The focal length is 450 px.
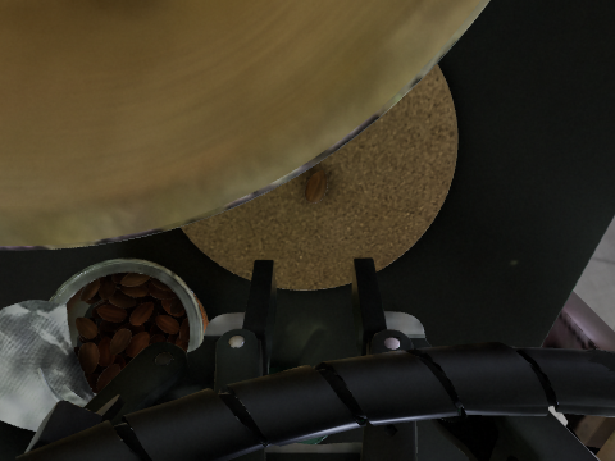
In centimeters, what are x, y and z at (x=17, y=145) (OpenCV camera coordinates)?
(-9.4, -2.8, 14.9)

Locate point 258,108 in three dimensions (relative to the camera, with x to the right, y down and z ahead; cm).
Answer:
(-1.4, -3.6, 13.2)

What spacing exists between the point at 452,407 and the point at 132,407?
7.8 centimetres

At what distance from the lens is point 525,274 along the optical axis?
0.320 m

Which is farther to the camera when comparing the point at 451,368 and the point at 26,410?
the point at 26,410

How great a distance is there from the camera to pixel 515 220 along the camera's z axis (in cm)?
30.1

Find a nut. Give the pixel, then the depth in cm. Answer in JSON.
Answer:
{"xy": [314, 183], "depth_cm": 27.0}

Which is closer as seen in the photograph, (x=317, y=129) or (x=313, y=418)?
(x=313, y=418)

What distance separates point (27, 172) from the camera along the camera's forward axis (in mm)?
140

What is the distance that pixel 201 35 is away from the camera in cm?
17.7

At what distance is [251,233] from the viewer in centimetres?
29.1

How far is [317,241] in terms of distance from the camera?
29.4cm

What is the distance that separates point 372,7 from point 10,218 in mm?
116

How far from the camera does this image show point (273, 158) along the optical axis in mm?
123

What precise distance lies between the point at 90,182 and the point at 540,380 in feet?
0.407

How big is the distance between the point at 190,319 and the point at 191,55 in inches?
5.58

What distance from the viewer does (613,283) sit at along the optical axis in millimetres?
1213
